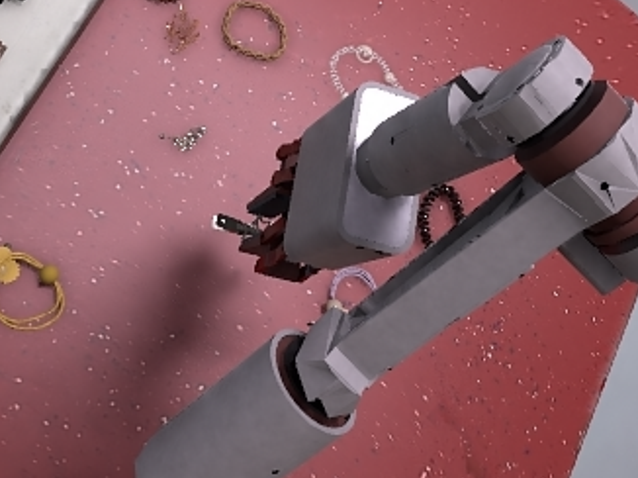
1. What is the depth value of the spot at (353, 439) (mm)? Leave out the unit.
720
2. Please give distance of the spot at (182, 439) from the spot at (552, 337). Report lengths in mm. Leave out the unit.
476
3. How far from the camera would you say the spot at (20, 214) is (mm)? Leave out the unit.
648
4. How far from the spot at (20, 214) is the spot at (353, 439) (mm)? Leave out the unit.
307
5. How much farther from the camera is the spot at (182, 439) than the spot at (595, 89) (mm)? Leave out the unit.
86
6. Distance between the spot at (351, 218) and the spot at (271, 153) please
Report lengths in mm. Leave out the unit.
303
